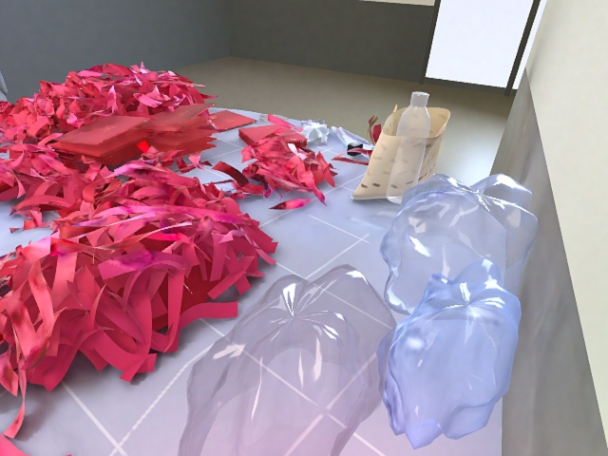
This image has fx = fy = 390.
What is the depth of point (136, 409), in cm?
41.1
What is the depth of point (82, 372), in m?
0.442
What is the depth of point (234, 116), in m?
1.247
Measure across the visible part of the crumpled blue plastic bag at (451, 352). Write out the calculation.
Physical size ≈ 17.5 cm
Endpoints: (436, 437), (465, 282)
Size in pixels = √((465 − 436)² + (437 − 282)²) = 158 px
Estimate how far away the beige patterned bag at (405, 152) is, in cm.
75.5
